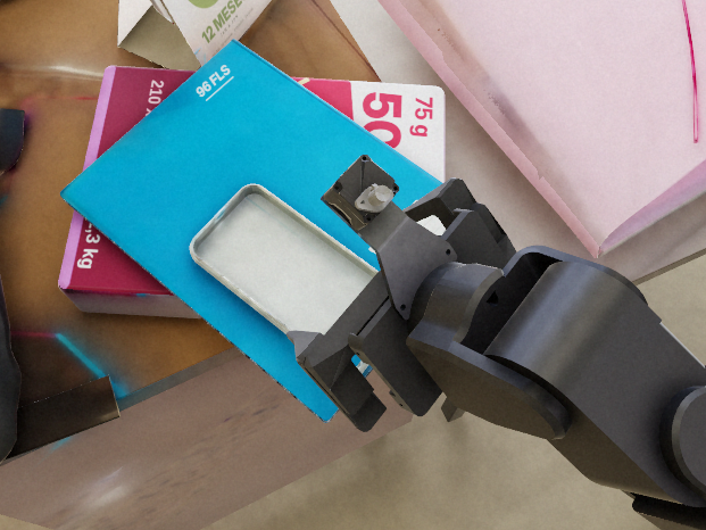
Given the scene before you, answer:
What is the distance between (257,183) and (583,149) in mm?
265

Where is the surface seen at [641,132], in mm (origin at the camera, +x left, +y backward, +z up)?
(-234, -591, 108)

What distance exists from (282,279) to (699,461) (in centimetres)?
31.5

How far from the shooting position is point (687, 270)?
4.740 ft

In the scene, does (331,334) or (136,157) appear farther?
(136,157)

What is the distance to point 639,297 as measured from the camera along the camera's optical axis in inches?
12.50

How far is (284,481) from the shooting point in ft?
3.894

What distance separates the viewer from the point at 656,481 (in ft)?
1.007

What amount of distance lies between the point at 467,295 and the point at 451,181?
104 millimetres

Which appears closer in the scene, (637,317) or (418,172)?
(637,317)

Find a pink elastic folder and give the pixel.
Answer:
[603, 21]

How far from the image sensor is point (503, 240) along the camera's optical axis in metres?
0.445

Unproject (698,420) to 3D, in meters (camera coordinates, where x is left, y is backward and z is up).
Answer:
(-0.142, -0.304, -0.064)

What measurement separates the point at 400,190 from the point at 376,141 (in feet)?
0.161

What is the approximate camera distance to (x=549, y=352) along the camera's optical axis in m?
0.306

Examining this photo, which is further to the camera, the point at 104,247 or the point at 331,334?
the point at 104,247

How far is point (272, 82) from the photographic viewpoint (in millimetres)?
615

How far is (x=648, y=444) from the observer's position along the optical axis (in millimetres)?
308
